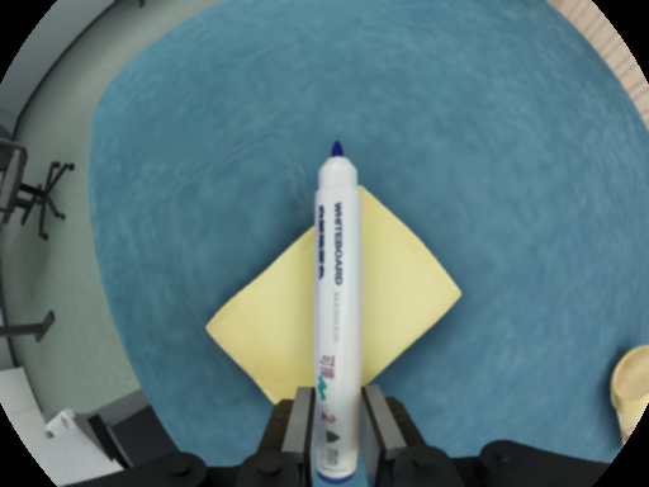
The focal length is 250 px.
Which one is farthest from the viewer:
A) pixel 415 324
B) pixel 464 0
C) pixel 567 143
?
pixel 464 0

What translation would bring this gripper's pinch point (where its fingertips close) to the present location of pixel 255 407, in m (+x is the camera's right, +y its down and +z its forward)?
(-0.044, 0.033, 0.045)

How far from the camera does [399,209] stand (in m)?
0.122

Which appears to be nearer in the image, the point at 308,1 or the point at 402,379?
the point at 402,379

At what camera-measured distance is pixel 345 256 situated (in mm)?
73

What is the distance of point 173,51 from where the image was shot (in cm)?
15.8

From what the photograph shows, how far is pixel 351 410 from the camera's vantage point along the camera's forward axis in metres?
0.067

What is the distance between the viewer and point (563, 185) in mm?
114

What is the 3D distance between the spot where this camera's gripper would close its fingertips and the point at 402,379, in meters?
0.055

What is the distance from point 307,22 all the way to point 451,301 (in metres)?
0.221

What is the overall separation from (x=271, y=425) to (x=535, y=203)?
176 millimetres

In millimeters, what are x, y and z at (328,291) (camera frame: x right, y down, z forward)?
(1, 14, 72)

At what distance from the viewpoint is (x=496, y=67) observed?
0.128 metres

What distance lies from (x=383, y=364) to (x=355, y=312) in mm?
38

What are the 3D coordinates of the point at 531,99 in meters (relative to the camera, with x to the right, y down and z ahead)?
(0.161, -0.112, 0.123)

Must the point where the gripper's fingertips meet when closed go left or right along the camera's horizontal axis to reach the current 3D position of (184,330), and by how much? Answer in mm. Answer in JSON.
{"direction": "left", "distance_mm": 87}

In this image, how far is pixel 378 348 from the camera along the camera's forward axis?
0.093 m

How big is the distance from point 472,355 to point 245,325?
0.386 ft

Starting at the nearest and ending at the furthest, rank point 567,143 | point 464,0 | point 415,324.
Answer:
1. point 415,324
2. point 567,143
3. point 464,0

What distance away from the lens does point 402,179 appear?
0.124 meters

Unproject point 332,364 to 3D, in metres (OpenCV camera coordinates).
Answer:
(0.002, 0.036, 0.069)

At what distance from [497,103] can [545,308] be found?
5.50 inches

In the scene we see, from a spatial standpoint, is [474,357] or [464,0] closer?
[474,357]

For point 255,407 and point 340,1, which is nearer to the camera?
point 255,407

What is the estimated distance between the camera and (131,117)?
151 mm

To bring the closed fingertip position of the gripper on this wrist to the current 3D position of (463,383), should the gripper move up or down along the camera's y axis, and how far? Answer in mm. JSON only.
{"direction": "down", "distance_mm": 18}
